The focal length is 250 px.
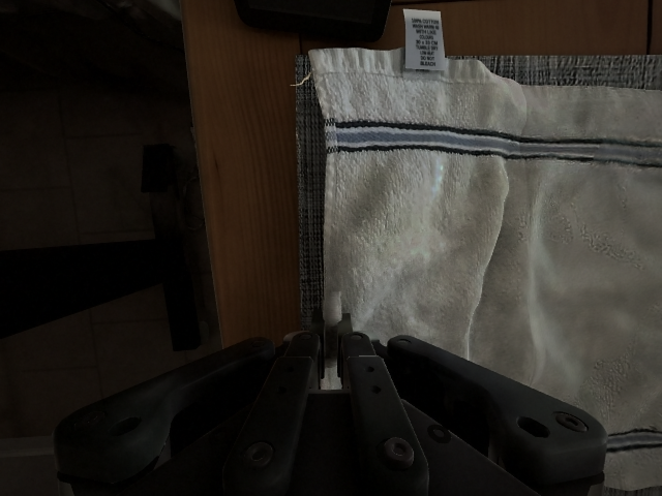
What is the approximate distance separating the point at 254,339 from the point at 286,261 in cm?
9.4

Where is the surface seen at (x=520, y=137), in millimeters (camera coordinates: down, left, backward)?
(-80, -139, -181)

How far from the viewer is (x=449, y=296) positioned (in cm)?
16.5

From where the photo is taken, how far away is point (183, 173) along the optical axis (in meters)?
0.791

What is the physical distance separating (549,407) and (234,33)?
25.7 centimetres

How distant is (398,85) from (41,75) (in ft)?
3.924

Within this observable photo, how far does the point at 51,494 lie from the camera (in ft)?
2.203

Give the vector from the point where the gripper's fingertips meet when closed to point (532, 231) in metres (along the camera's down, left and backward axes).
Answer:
(-0.057, -0.144, -0.030)

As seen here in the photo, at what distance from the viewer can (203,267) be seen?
81.7 cm

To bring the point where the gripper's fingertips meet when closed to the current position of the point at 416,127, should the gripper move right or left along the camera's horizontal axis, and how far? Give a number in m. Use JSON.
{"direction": "right", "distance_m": 0.052}

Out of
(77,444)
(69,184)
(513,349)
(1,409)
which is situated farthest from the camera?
(1,409)

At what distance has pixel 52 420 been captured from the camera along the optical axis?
0.855 meters

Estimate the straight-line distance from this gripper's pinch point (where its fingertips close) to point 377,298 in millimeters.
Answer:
32

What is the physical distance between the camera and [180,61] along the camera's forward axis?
577 millimetres

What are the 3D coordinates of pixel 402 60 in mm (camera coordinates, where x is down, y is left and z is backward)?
(-107, -41, -140)

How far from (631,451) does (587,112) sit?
272 millimetres

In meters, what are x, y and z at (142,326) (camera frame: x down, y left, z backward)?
(0.262, 0.634, -0.831)

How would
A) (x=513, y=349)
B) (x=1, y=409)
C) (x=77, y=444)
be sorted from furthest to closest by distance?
(x=1, y=409), (x=513, y=349), (x=77, y=444)

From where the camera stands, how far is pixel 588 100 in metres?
0.179

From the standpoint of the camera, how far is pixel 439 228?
0.523 ft

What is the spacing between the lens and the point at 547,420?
0.058 m

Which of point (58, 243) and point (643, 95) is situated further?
point (58, 243)

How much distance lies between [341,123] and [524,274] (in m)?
0.161

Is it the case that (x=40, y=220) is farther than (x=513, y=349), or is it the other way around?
(x=40, y=220)

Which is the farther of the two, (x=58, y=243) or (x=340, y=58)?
(x=58, y=243)

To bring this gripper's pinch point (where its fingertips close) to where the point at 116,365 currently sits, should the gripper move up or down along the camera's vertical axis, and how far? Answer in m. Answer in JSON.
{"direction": "down", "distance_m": 0.353}

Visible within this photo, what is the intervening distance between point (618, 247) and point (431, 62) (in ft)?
0.638
